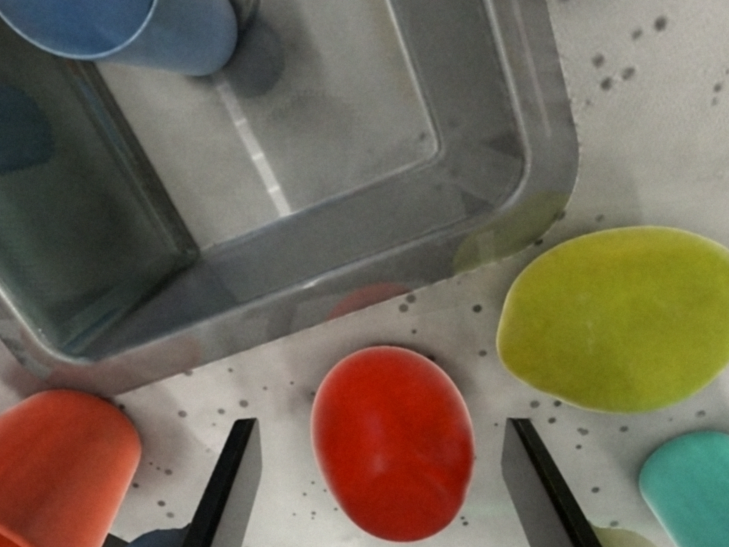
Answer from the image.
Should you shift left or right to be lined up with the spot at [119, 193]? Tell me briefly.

Left, that's it.

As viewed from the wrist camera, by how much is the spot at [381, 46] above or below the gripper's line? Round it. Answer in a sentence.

The spot at [381, 46] is 12 centimeters up.

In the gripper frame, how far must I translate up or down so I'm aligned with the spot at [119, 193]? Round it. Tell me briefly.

6 centimeters up relative to the gripper axis.

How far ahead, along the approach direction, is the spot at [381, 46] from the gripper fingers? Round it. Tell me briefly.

About 8 centimeters along the axis.

